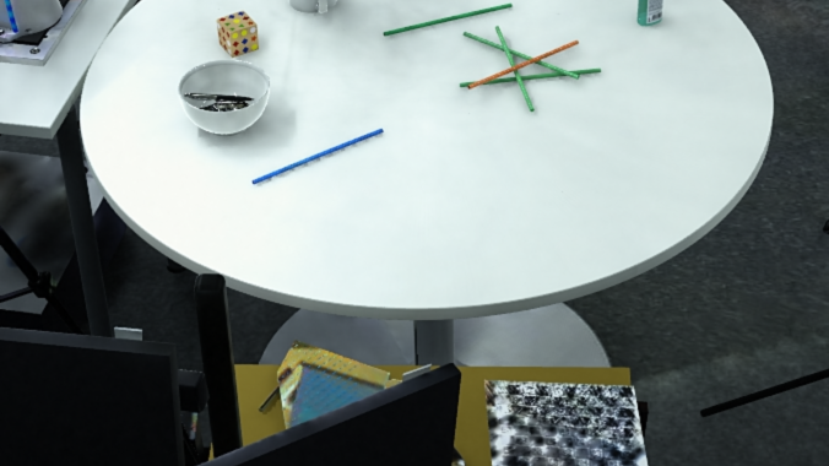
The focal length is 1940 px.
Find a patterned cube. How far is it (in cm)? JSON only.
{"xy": [234, 36], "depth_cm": 342.5}
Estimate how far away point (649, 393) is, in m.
3.827
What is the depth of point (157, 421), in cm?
212.9
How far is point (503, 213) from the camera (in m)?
3.097
